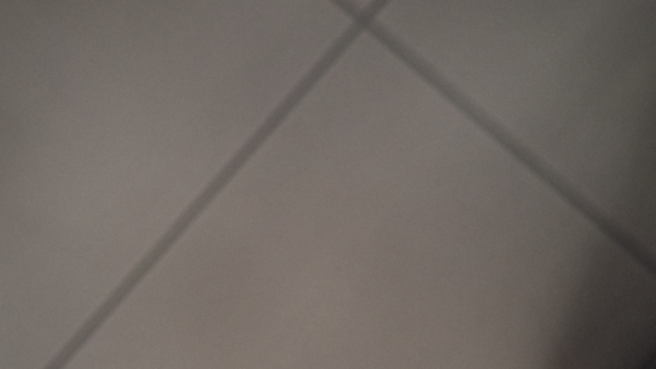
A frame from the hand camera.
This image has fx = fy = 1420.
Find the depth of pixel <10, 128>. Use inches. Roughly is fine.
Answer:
Its depth is about 40 inches.
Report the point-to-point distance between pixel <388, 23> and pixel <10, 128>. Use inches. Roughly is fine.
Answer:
My estimate is 11 inches.
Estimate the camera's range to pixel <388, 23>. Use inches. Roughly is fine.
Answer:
The depth is 40 inches.
